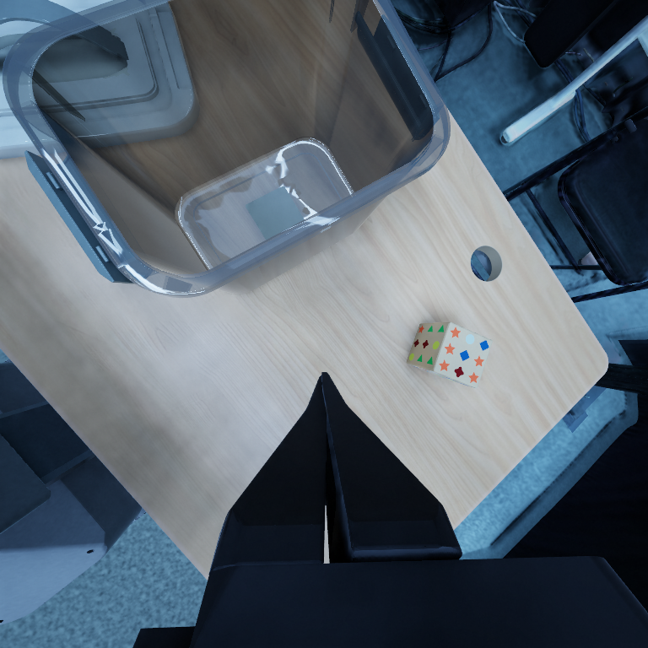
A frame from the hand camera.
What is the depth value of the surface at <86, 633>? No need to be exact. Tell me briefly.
About 72 cm from the camera.
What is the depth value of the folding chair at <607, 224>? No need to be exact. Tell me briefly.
About 54 cm from the camera.
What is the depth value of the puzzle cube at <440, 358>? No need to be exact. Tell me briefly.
About 23 cm from the camera.
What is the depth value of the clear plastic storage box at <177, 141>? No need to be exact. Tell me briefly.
About 19 cm from the camera.
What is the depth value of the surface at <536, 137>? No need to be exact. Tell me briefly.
About 104 cm from the camera.
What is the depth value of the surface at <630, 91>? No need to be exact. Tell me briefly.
About 98 cm from the camera.
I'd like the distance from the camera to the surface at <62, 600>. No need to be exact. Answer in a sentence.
The camera is 72 cm from the surface at <62, 600>.
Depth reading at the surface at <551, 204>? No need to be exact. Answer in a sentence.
I'd say 105 cm.
